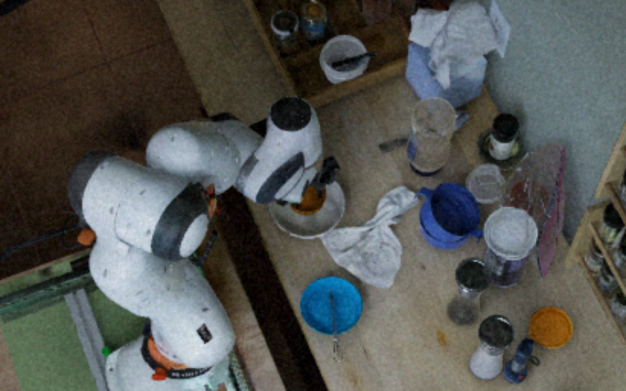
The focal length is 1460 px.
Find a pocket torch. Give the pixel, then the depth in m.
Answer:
(520, 373), 2.620 m

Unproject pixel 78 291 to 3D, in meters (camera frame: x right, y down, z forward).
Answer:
(-0.442, 0.181, 2.736)

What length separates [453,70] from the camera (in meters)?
2.777

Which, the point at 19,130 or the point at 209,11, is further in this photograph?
the point at 19,130

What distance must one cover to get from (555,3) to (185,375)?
89.3 centimetres

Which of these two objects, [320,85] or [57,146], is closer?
[320,85]

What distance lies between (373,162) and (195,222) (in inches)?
34.15

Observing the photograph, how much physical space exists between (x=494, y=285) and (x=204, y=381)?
22.78 inches

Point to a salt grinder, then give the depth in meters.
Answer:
(497, 329), 2.505 meters

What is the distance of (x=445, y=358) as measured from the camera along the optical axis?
2680mm

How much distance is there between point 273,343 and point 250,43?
3.152 ft

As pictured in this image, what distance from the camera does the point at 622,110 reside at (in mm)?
2336

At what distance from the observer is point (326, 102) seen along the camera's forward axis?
2894 mm

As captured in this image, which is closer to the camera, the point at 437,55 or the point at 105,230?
the point at 105,230

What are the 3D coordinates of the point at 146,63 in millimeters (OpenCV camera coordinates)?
(-451, -360, 3966)

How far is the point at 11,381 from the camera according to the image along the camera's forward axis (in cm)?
271.1

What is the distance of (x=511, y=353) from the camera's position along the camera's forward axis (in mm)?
2684

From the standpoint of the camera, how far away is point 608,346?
8.828ft

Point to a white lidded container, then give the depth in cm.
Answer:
(518, 230), 256.1 cm

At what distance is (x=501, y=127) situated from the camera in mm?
2742
